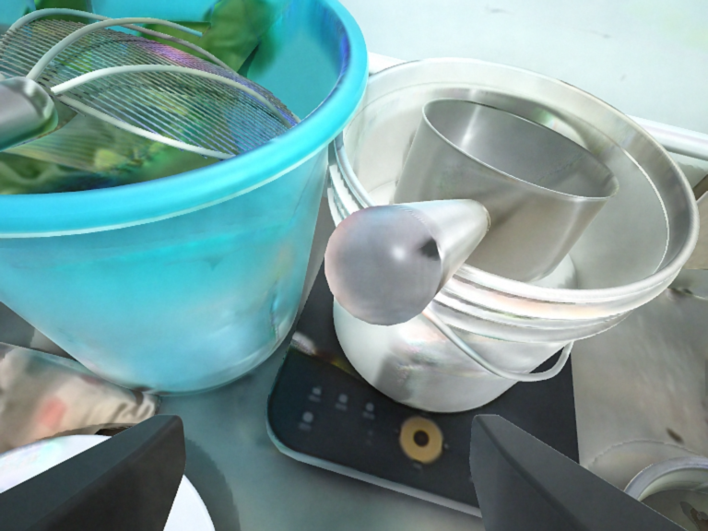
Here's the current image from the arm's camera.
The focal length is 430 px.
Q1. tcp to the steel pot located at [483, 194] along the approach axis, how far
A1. 0.217 m

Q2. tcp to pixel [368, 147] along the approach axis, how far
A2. 0.320 m

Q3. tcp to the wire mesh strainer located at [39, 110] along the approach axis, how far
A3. 0.154 m

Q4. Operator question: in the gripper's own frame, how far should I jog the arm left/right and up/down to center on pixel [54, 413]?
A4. 0.259 m left; 0.162 m down

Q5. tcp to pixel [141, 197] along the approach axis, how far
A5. 0.118 m

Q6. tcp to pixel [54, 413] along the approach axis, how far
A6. 0.272 m

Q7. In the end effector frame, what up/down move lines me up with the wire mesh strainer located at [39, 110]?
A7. 0.075 m up

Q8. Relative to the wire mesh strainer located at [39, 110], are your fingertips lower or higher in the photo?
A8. lower

